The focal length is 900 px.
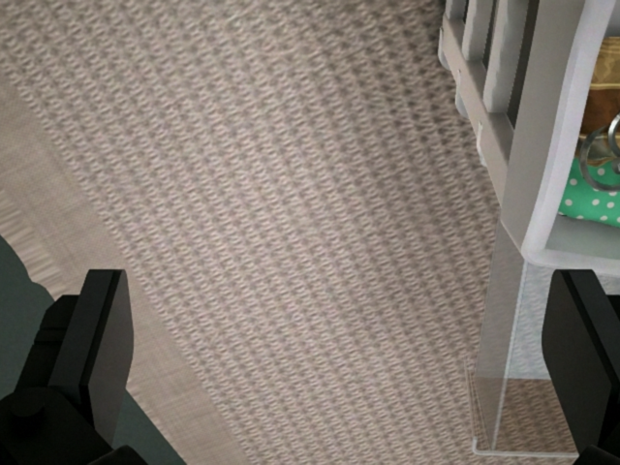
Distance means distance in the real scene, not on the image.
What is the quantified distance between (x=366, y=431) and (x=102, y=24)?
346mm

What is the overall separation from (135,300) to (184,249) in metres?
0.054

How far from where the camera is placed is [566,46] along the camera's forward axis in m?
0.270

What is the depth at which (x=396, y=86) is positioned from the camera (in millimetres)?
519

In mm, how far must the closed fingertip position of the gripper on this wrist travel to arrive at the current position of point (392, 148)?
359

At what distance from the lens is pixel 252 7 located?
494mm

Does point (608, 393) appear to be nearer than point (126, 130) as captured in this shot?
Yes

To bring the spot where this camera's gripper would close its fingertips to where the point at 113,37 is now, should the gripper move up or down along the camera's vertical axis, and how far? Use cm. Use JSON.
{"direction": "up", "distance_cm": 12.1}

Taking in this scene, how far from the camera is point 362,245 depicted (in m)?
0.576

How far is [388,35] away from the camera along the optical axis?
1.651 feet

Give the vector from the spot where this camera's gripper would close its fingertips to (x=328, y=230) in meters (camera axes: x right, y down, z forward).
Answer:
(0.006, -0.013, 0.381)

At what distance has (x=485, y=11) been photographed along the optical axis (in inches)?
16.27

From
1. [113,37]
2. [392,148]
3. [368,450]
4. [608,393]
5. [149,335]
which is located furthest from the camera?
[368,450]

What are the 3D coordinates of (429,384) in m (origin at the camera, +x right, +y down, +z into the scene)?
(0.085, 0.107, 0.637)

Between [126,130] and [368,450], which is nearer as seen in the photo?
[126,130]

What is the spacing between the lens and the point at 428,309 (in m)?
0.603

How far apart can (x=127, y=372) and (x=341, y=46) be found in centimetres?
35.7

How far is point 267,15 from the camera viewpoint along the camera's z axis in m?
0.497

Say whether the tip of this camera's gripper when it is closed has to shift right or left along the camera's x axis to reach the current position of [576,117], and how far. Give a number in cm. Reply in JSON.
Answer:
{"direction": "right", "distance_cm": 7.7}

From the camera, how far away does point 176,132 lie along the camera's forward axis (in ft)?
1.748

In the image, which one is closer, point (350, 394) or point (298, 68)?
point (298, 68)

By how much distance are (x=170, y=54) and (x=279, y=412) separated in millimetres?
277

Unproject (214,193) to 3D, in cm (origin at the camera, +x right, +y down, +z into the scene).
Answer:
(-5.9, -2.4, 55.5)

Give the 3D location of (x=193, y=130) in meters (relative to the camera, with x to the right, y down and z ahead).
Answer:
(-0.069, -0.061, 0.532)

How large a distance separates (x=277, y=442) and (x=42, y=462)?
550 mm

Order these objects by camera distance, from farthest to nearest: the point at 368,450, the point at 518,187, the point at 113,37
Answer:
the point at 368,450
the point at 113,37
the point at 518,187

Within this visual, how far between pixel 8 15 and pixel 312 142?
7.34 inches
